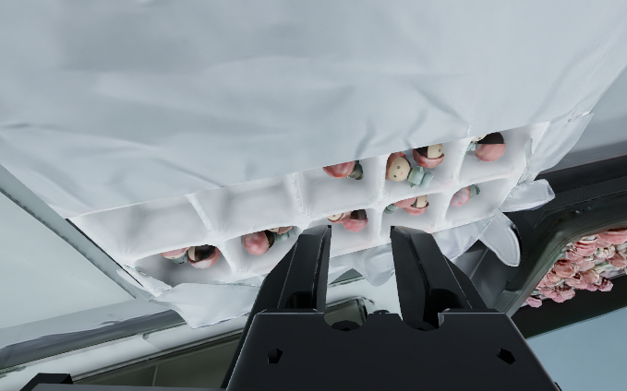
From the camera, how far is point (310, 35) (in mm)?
93

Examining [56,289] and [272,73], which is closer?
[272,73]

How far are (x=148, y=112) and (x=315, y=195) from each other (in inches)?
3.62

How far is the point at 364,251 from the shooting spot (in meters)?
0.196

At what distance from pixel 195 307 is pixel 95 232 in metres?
0.076

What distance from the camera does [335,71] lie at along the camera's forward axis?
0.336 feet

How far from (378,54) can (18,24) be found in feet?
0.340

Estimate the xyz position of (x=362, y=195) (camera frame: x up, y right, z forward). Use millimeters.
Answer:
(2, 31, 166)

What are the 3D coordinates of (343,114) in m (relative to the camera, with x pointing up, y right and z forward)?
(0.035, 0.014, 0.116)

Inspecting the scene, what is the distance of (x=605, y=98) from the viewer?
0.167 meters

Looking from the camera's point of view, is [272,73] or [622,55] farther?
[622,55]

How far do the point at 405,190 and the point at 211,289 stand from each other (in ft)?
0.435

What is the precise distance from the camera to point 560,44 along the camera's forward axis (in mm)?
105

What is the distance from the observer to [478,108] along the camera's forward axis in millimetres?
124

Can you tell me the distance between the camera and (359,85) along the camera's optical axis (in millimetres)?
108

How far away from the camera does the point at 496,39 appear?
0.100 m

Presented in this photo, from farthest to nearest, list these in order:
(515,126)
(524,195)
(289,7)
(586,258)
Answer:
(586,258)
(524,195)
(515,126)
(289,7)
